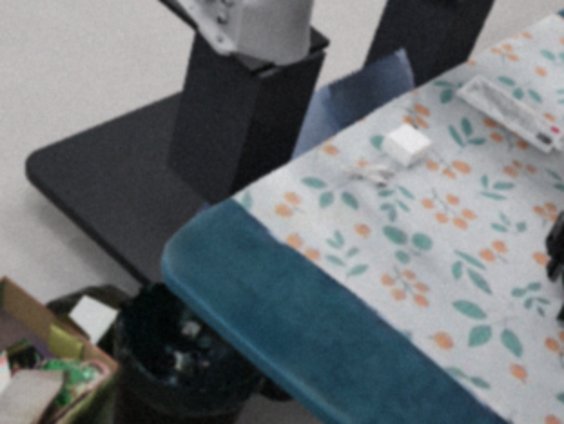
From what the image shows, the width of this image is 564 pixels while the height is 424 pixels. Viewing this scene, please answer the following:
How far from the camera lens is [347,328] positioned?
115.5cm

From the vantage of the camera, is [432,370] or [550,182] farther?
[550,182]

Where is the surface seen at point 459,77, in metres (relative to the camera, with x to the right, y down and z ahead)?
(0.283, -0.216, 1.591)

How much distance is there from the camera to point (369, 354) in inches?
44.69

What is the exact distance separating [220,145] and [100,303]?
1.271 feet

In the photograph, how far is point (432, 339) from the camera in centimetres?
117.4

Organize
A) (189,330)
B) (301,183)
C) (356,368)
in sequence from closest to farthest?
(356,368) < (301,183) < (189,330)

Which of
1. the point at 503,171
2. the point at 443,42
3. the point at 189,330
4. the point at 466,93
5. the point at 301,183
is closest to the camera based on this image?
the point at 301,183

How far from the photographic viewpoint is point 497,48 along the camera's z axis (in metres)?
1.692

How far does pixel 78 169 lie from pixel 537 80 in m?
0.921

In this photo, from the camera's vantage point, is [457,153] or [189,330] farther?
[189,330]

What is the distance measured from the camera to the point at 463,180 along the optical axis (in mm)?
1406

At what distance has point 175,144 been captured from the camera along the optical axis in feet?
5.470

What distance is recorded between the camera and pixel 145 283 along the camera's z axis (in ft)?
6.193

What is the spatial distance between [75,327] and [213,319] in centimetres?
51.6

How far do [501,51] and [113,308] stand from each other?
805 mm

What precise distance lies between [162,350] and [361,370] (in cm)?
67.8

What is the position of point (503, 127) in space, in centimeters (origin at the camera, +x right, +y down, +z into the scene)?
(34.0, -13.0, 152.6)

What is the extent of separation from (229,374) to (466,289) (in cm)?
59.8

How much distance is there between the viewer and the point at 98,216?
1.962 m

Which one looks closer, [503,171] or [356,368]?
[356,368]

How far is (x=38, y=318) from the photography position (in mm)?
1612

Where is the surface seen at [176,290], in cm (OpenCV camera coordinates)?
(-11.9, 9.0, 115.7)
